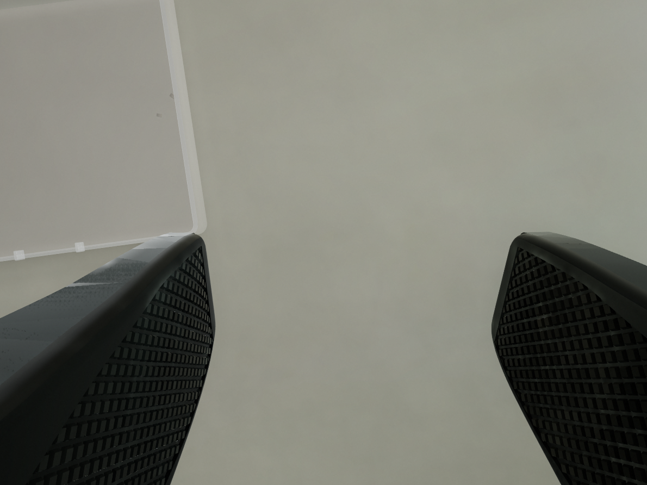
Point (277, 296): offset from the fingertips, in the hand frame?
22 mm left, 52 mm down, 76 mm forward

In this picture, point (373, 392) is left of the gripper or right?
Right

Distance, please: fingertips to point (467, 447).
Approximately 134 mm

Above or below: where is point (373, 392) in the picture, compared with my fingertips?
Below

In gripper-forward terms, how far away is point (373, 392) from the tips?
Approximately 62 mm

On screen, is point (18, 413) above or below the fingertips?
Below

